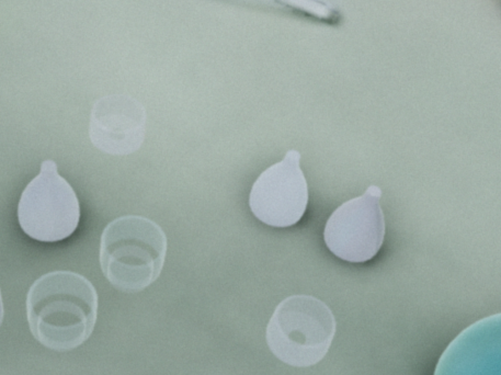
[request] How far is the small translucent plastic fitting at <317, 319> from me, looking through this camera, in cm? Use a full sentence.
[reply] The camera is separated from the small translucent plastic fitting at <317, 319> by 27.3 cm.
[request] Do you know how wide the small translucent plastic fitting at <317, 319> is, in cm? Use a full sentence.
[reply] The width across the small translucent plastic fitting at <317, 319> works out to 1.9 cm.
